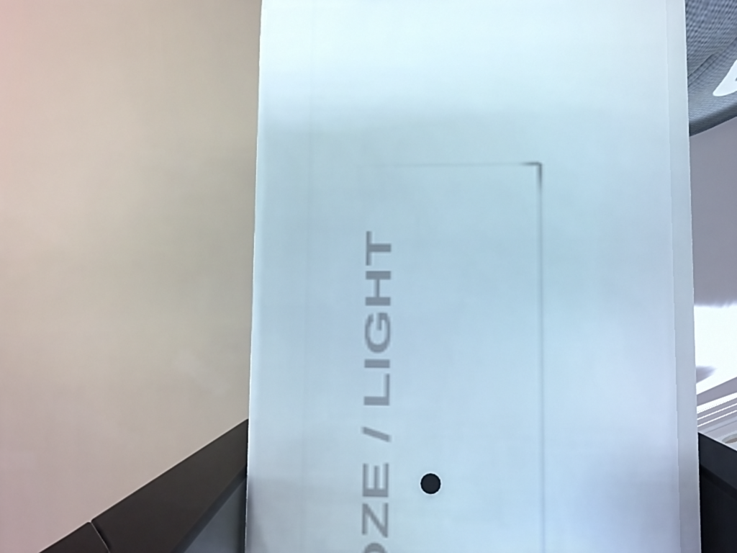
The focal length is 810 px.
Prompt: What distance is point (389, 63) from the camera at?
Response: Looks like 90 millimeters.

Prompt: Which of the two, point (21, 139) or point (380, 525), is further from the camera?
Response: Point (21, 139), by depth.

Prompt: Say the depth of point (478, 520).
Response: Its depth is about 84 millimeters.

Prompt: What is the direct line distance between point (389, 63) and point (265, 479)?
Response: Close to 47 millimeters.

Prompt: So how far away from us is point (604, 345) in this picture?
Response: The camera is 84 millimeters from point (604, 345).

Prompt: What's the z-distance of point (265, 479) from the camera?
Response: It's about 86 millimeters away.

